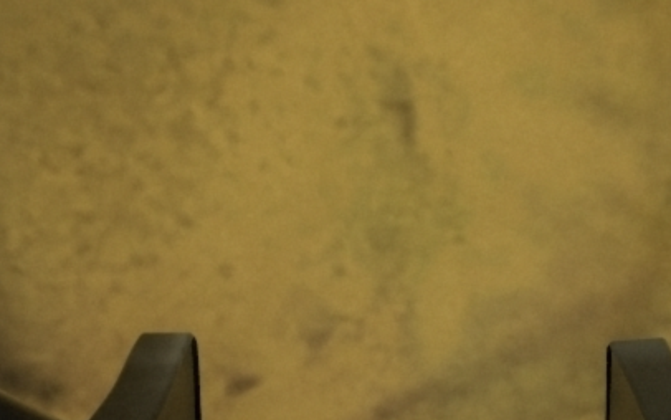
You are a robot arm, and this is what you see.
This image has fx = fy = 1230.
Operator: Find the real distance, not the image one, between the point at x=22, y=238 and the point at x=438, y=359. Answer in metres. Leave out the unit.
Robot: 0.081
Operator: Looking at this photo, what's the depth of the point at x=476, y=391, in metres? Leave out the unit.
Robot: 0.236
Operator: From where this photo was taken, how far away is the point at x=161, y=212, in metres? Leave out the unit.
Robot: 0.227
Operator: Work out how far the point at x=438, y=359 is from the camera's viewpoint. Answer in metres. Leave out the unit.
Robot: 0.235
Operator: Camera-to-point at x=402, y=247 range, in metres? Leave out the unit.
Robot: 0.227
Operator: How far would I have to move to get from the point at x=161, y=212 to the point at x=476, y=391 in a straight line, in metres? Leave out the unit.
Robot: 0.069
Operator: Find the distance between the point at x=22, y=238 and the camera. Answer in metres. Leave out the unit.
Robot: 0.230
